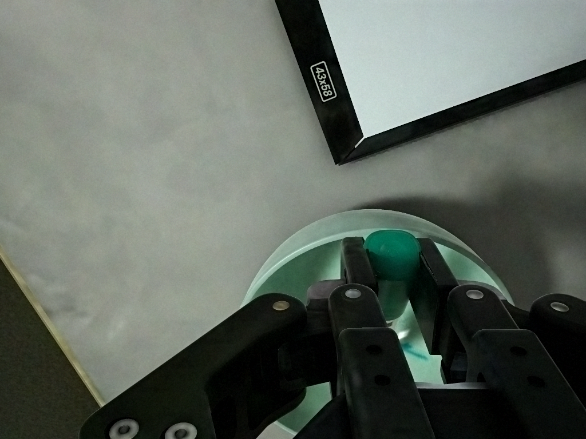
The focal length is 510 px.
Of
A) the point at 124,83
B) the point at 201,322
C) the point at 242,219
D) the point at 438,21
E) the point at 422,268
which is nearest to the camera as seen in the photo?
the point at 422,268

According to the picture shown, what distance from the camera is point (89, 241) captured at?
12.98 inches

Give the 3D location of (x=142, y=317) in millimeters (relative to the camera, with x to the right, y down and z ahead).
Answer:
(-106, 69, 357)

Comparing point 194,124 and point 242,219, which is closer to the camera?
point 194,124

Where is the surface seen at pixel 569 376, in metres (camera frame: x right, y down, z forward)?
(0.067, 0.038, 0.122)

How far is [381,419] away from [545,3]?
238mm

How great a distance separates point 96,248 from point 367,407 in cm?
28.7

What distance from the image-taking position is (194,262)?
13.18 inches

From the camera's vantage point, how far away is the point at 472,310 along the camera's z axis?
12.0 cm

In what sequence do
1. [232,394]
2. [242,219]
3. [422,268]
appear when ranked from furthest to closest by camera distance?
[242,219]
[422,268]
[232,394]

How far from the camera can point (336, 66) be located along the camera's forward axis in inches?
10.23

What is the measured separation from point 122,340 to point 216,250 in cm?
10.7

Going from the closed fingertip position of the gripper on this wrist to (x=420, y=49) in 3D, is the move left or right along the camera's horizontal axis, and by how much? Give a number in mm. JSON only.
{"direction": "right", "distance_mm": 33}

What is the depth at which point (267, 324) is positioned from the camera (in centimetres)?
11.4

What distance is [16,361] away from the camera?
139.0 centimetres

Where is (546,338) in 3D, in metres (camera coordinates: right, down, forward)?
(0.060, 0.028, 0.119)

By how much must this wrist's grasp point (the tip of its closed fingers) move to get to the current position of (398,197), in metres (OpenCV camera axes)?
(0.033, -0.028, 0.136)

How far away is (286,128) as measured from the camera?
0.957 feet

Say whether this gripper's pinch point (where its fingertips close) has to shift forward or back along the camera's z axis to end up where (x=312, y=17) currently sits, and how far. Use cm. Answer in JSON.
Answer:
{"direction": "forward", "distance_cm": 7.6}

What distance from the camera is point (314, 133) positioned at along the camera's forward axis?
0.959ft

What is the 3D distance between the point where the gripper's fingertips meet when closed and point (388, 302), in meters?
0.014

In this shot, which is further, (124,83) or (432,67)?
(124,83)

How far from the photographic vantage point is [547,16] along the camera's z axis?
0.808 ft

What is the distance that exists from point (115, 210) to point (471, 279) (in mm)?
220

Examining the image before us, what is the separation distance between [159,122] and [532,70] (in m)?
0.203

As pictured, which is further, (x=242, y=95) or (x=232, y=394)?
(x=242, y=95)
